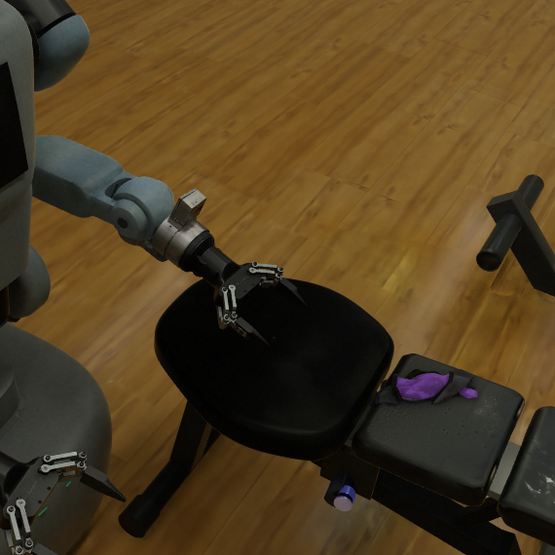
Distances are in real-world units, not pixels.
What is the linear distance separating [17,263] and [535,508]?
80.1 centimetres

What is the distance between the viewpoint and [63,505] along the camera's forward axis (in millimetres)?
1474

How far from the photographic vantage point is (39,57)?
1.168m

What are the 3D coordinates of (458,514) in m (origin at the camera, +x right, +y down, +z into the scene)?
(0.304, 0.398, 1.515)

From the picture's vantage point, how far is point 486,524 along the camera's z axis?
151.9cm

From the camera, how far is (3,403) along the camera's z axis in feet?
4.845

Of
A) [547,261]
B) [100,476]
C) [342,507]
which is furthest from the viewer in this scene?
[547,261]

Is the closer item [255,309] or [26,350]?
[255,309]

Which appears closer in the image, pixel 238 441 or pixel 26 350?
pixel 238 441

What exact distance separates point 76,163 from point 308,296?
47.1cm

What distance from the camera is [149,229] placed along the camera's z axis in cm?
135.2

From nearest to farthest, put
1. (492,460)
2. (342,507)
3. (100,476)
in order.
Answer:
(100,476), (492,460), (342,507)

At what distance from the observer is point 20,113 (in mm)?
1098

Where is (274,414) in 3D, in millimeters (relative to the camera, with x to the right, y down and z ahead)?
(-5, 209, 1374)

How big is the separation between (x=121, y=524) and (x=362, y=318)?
1.966 feet

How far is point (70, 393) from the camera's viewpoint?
62.43 inches

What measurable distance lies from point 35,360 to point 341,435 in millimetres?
601

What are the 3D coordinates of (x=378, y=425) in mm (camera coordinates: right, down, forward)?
(154, 227, 1376)

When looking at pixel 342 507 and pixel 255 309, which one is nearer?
pixel 342 507

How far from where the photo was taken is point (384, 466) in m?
1.358

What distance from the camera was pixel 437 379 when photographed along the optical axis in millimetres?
1429

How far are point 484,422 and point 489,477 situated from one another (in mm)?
109

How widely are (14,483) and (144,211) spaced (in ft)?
1.547
